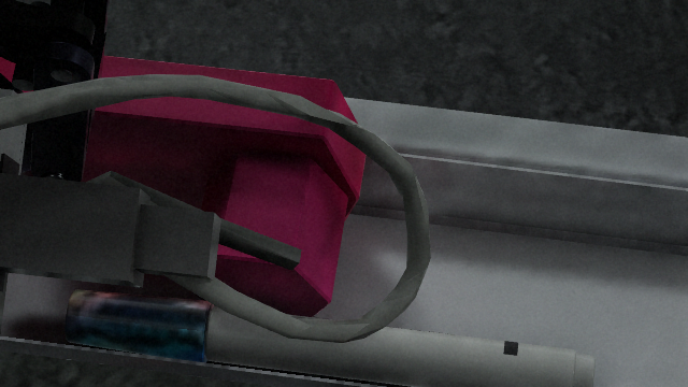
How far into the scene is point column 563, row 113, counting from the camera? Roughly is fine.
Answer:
67 in
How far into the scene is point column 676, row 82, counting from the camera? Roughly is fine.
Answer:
69 in
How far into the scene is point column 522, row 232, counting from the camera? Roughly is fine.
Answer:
22 in
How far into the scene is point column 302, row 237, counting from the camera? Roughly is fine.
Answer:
19 in
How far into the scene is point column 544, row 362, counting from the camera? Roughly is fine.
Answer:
19 in
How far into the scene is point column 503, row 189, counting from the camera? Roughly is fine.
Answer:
21 in
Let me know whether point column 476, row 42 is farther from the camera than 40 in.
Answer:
yes
